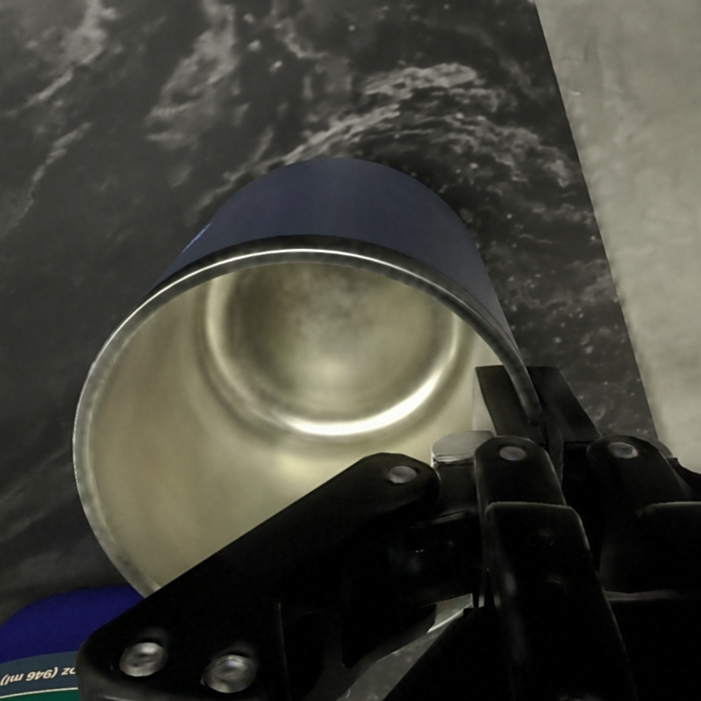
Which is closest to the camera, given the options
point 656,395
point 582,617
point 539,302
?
point 582,617

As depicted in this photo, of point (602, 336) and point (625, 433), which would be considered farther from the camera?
point (602, 336)

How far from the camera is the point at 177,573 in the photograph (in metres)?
0.17

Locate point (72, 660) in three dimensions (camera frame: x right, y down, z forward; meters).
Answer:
(-0.091, 0.102, 0.254)

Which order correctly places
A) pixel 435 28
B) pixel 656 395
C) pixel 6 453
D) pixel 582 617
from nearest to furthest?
pixel 582 617, pixel 435 28, pixel 6 453, pixel 656 395

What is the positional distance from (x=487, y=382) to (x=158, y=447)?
0.08 metres

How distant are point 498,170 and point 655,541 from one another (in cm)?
15.9

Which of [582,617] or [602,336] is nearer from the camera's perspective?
[582,617]

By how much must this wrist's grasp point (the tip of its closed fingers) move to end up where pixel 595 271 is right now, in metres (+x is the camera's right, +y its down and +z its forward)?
(0.043, -0.038, 0.078)

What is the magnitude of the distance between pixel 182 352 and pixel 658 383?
0.30 m

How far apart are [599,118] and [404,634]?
31.2cm

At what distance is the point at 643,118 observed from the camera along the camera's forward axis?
1.207 ft

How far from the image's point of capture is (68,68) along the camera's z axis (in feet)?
0.75

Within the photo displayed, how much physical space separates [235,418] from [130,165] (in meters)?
0.09

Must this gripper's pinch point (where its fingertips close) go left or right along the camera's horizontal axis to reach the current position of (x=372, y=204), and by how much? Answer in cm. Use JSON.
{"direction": "left", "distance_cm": 3.1}

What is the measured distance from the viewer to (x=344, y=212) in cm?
15.4

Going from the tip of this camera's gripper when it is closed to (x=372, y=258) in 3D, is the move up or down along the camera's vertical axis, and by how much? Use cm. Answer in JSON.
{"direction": "up", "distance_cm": 2.8}

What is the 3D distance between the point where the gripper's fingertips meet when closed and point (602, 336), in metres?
0.10

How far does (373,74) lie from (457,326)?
7.8cm

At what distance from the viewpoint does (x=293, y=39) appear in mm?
225

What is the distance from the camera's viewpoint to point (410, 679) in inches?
3.27

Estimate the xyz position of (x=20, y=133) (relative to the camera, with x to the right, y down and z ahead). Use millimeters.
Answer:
(-100, -66, 235)

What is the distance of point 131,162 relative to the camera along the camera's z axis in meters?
0.24

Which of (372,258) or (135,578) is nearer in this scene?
(372,258)

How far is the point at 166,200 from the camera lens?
0.24 metres

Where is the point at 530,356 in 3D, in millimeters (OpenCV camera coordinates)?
(60, 2, 258)

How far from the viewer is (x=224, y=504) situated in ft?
0.64
